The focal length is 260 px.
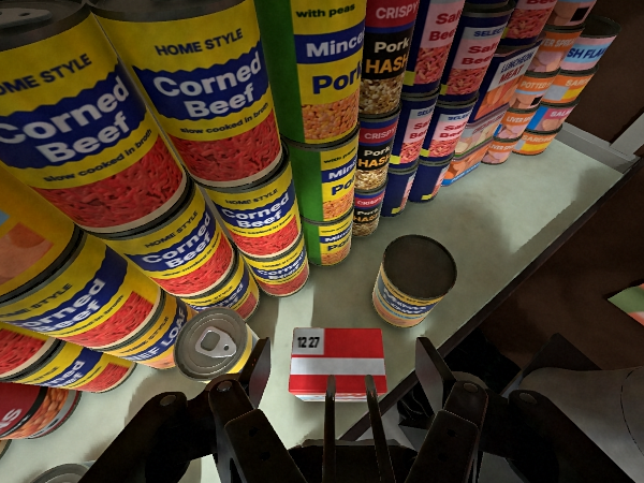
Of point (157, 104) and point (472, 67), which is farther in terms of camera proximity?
point (472, 67)

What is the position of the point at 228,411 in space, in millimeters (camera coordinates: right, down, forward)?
(-31, 57, 92)

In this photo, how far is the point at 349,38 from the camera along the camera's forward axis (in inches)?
5.51

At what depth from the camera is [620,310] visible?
527mm

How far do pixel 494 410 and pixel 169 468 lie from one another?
0.385 feet

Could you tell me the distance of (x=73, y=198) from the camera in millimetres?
126

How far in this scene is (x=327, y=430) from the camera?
66 mm

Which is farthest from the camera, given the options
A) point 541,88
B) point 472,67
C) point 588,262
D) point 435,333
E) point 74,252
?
point 588,262

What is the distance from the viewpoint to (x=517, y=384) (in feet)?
1.190

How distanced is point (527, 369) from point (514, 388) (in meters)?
0.035

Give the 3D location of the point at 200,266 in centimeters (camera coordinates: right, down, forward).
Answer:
(-8.9, 1.8, 19.9)

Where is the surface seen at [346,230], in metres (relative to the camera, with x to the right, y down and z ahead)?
(0.027, -0.013, 0.287)

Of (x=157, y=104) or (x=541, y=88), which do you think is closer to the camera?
(x=157, y=104)

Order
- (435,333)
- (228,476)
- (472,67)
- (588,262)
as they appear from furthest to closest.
(588,262)
(435,333)
(472,67)
(228,476)

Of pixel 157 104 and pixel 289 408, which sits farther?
pixel 289 408

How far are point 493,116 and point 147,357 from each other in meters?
0.466

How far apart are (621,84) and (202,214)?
59.9cm

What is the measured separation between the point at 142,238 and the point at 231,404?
0.361 ft

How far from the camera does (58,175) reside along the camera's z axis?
0.116 metres

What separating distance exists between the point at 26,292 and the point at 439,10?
301 mm

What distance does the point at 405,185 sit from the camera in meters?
0.323

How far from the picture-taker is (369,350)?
18.1 cm

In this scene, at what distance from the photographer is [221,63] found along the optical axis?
0.113 meters
